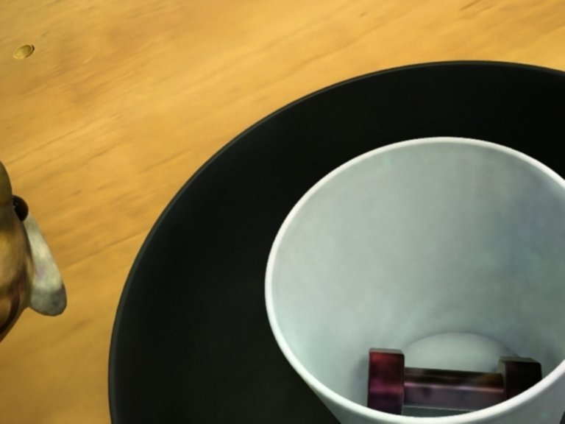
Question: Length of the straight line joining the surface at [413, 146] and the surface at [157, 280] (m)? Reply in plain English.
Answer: About 0.084 metres, straight-line.

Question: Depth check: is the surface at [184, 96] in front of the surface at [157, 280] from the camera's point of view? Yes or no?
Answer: no

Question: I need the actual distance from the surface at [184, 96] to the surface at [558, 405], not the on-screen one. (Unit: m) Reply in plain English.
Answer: Straight line: 0.235 metres.

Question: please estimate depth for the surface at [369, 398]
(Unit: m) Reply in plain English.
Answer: Maybe 0.237 metres.

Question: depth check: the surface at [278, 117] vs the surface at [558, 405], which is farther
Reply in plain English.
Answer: The surface at [278, 117].

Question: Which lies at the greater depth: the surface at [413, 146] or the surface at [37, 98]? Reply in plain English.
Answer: The farther one is the surface at [37, 98].

